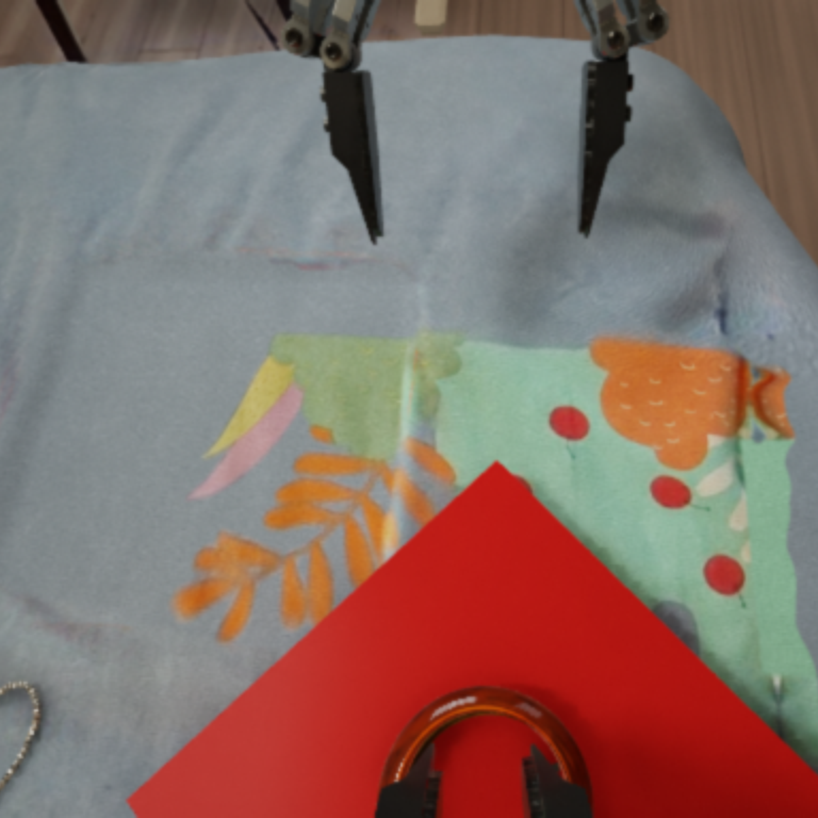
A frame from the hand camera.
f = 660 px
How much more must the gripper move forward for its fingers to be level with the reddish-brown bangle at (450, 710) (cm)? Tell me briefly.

Close to 4.4 cm.

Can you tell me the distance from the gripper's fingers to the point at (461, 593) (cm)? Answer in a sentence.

Distance is 9.4 cm.

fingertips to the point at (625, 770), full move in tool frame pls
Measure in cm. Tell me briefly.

Approximately 5.7 cm right, 4.3 cm down and 6.3 cm forward.

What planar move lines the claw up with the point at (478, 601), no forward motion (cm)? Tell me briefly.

Approximately 0.1 cm left and 1.5 cm up.

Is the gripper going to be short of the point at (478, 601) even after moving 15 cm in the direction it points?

no

